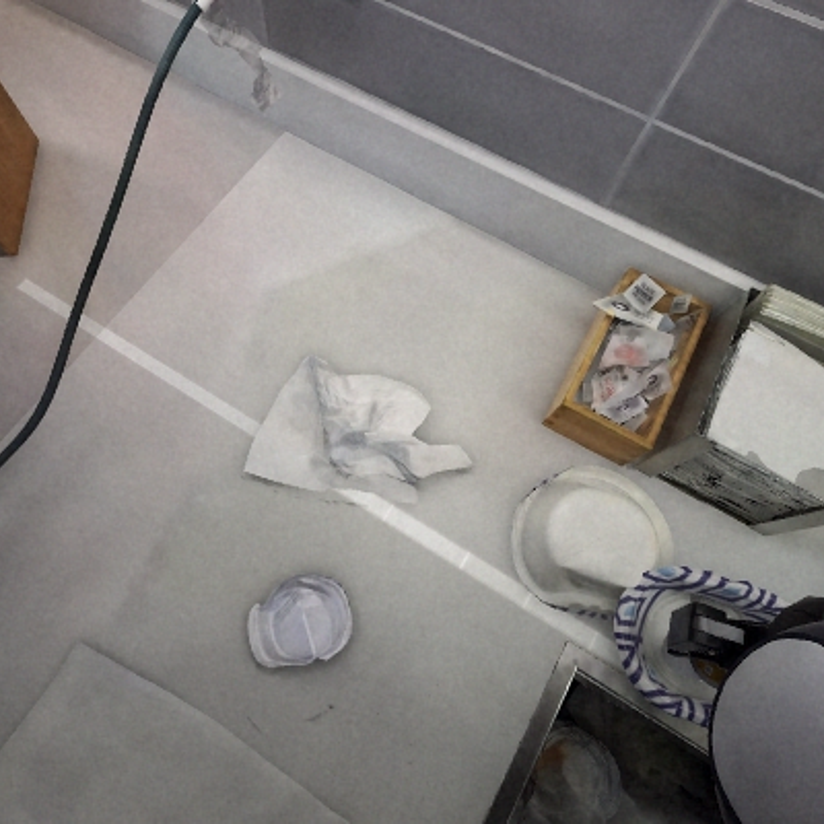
How broad is the crumpled whitish container @ (320, 616), in millimetres?
Answer: 93 millimetres
Please determine how far apart the paper bowl @ (586, 538) and the metal napkin holder @ (668, 448) are. I need it in millimetres.
Answer: 110 millimetres
Depth reading at the crumpled whitish container @ (320, 616), in millimetres?
Answer: 490 millimetres
